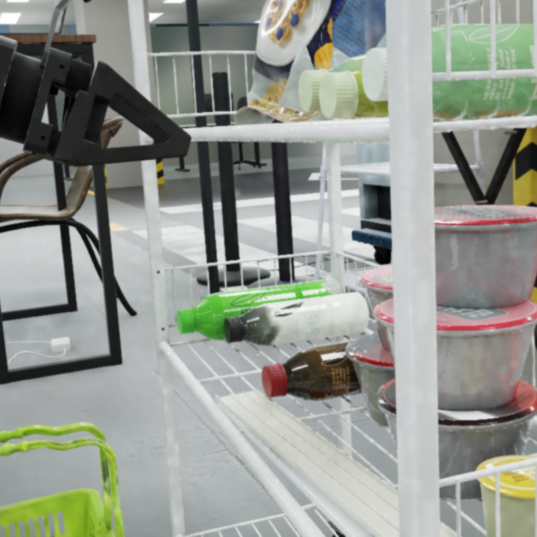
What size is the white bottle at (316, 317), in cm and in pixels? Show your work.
Real span ≈ 16.2 cm
Edges: (242, 328), (368, 310)
Span in pixels = √((368 − 242)² + (328 − 310)²) = 127 px
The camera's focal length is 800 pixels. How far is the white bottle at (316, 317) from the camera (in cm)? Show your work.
Depth = focal length × real span / span in pixels = 800 × 16.2 / 127 = 102.0 cm
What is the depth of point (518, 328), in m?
0.53
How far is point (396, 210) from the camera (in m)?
0.35
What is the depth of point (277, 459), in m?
0.64
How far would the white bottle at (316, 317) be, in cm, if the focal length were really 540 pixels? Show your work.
Depth = focal length × real span / span in pixels = 540 × 16.2 / 127 = 68.9 cm
